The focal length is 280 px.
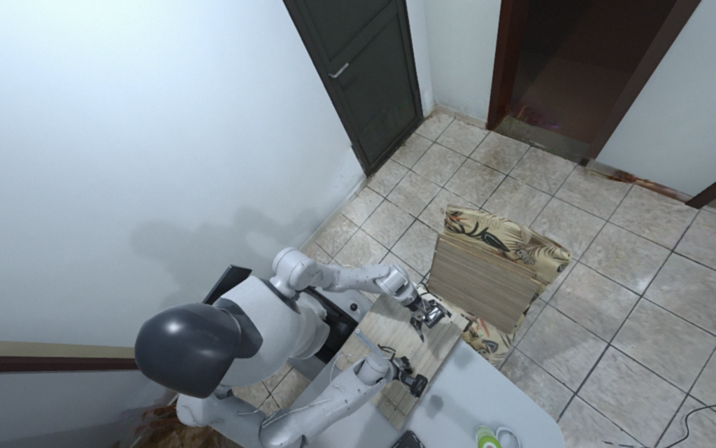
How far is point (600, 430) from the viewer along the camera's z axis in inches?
57.50

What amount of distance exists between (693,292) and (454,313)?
1523 mm

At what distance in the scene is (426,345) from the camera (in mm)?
1154

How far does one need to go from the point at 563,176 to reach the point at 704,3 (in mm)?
1100

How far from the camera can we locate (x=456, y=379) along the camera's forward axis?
110.7 centimetres

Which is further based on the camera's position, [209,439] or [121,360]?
[209,439]

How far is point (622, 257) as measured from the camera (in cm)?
174.3

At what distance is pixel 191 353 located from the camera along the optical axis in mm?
558

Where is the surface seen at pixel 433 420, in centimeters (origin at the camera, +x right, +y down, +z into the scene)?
(28.4, 74.2, 107.4)

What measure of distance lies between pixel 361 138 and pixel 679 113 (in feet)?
5.877

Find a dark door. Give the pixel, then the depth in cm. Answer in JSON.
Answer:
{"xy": [384, 115], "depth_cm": 232.6}

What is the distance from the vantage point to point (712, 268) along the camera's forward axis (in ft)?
5.231

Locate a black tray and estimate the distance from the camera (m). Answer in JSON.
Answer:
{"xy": [408, 437], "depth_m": 1.068}

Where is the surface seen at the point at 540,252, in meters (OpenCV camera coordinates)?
(0.665, 0.103, 1.032)

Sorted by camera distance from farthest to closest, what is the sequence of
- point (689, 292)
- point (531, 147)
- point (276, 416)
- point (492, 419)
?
point (531, 147)
point (689, 292)
point (492, 419)
point (276, 416)

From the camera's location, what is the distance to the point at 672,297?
62.73 inches

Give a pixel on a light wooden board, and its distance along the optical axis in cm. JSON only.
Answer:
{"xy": [390, 410], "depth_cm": 111.5}

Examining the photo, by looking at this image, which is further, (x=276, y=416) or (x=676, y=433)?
(x=676, y=433)

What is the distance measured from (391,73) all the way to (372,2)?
0.498 metres

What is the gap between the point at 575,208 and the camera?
1.944m
